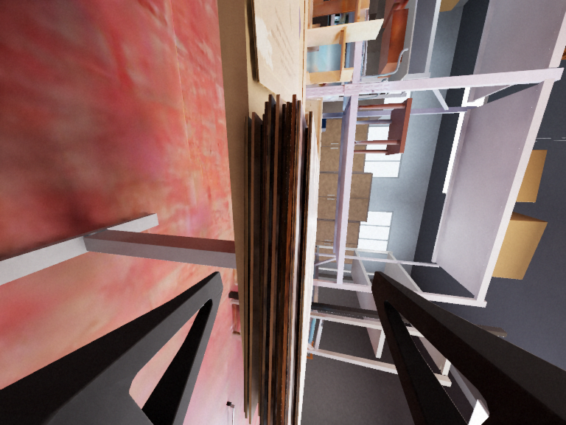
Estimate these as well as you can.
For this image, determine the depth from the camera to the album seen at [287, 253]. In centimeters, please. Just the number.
13.6
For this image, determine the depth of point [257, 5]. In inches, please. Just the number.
6.6
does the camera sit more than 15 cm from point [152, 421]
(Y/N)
N
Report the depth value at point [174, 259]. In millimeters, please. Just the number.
571
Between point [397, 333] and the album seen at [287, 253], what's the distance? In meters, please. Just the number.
0.075
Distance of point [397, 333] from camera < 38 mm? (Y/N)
N
